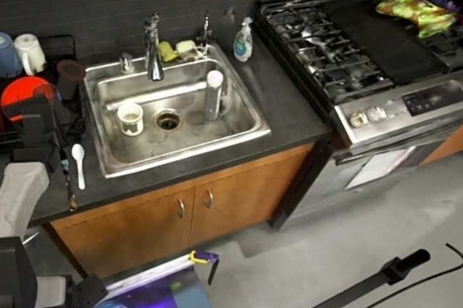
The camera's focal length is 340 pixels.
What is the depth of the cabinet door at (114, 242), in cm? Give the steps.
Real span ≈ 45.1 cm
Edge pixels: (73, 255), (190, 219)
Span in pixels = √((190 − 73)² + (255 − 219)²) = 122 px
Distance from the camera = focal length × real span / span in pixels = 340 × 45.1 / 122 = 125.7 cm
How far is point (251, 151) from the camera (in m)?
1.067
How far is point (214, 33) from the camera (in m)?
1.372
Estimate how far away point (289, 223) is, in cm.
169.5
